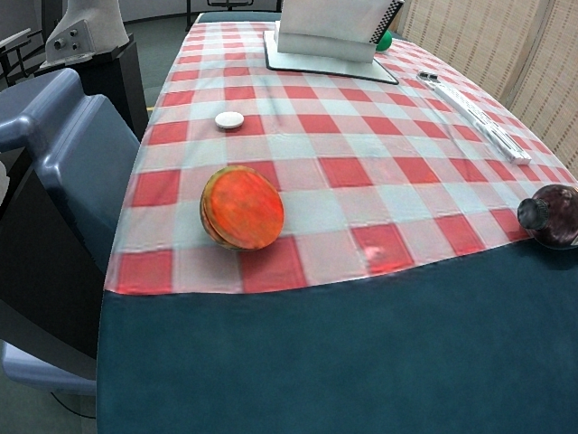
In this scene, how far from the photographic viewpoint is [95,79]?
44.9cm

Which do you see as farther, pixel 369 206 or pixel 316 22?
pixel 316 22

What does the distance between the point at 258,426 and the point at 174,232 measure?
0.431 feet

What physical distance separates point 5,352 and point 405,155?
37.09 inches

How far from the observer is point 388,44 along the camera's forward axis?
0.548 metres

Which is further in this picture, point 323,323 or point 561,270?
point 561,270

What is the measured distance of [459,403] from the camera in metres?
0.119

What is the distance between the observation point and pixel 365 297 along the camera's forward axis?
0.165 m

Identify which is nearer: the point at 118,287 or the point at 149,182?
the point at 118,287

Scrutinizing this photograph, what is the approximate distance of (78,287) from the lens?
11.43 inches

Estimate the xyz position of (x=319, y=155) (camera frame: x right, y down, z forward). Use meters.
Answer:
(0.028, -0.056, 0.253)

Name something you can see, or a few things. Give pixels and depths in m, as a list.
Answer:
- white folding stand (502, 137): 0.335 m
- white board (375, 70): 0.446 m
- small white disc (223, 119): 0.262 m

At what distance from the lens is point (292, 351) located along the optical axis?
0.139 metres

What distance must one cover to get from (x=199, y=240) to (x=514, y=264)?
264 mm

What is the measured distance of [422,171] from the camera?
259 millimetres

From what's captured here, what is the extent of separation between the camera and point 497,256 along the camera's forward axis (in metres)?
0.197

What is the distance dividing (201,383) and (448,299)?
16.4 cm

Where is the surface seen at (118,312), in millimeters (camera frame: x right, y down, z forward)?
(-101, 56, 138)
